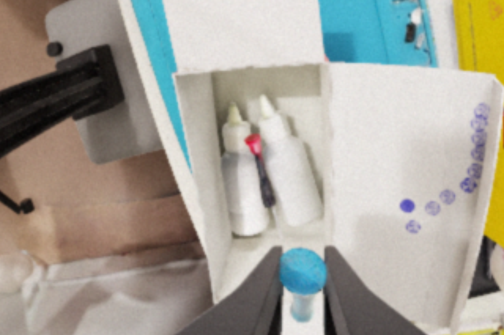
<question>The white dropper bottle at <306, 208>: nearer than 3.5 in to the end effector's fingertips? Return a boolean.</question>
<answer>False</answer>
